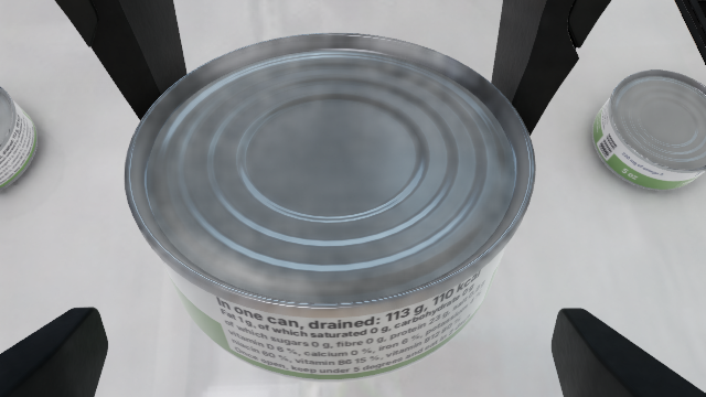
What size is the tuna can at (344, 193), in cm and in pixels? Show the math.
Physical span ≈ 8.4 cm
Opposite edges: (175, 291), (508, 99)
Apparent span = √((508 − 175)² + (291 − 99)²) = 384 px
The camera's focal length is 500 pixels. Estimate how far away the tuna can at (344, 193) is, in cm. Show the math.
Depth = focal length × physical span / apparent span = 500 × 8.4 / 384 = 10.9 cm
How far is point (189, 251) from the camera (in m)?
0.091
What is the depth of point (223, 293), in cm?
8.1
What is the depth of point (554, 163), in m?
0.376
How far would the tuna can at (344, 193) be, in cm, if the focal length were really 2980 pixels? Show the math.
Depth = focal length × physical span / apparent span = 2980 × 8.4 / 384 = 65.2 cm
